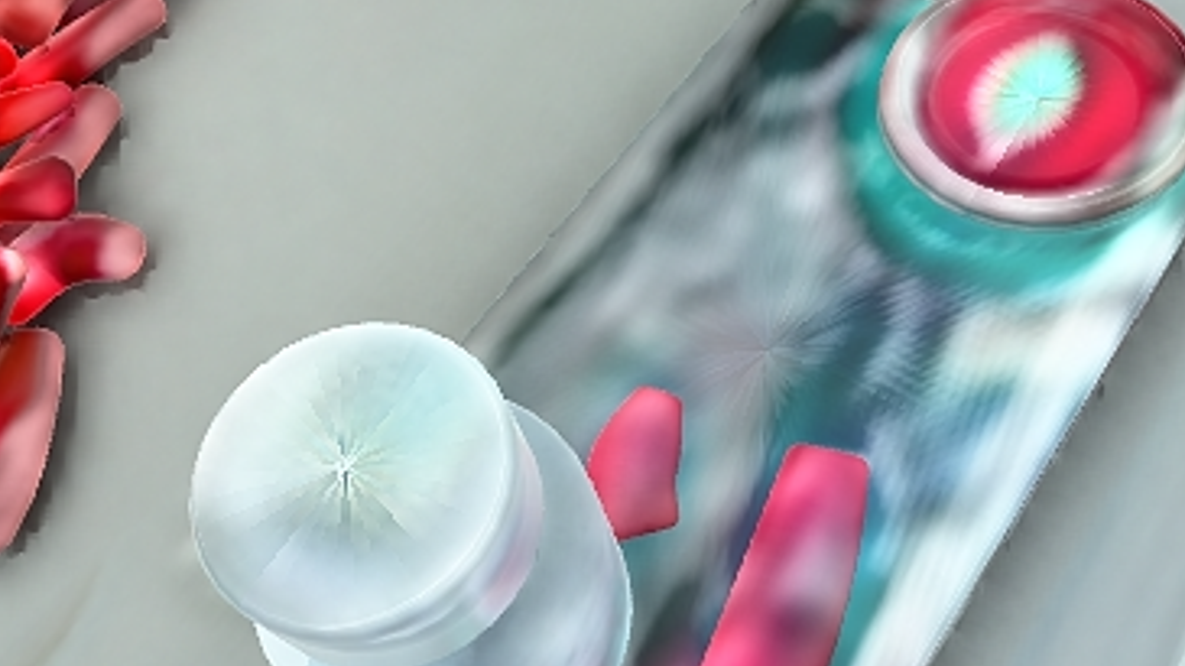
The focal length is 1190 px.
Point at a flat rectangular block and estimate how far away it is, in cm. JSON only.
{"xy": [897, 271], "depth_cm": 13.3}
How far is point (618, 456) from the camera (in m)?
0.127
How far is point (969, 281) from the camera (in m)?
0.131
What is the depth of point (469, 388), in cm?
8.8
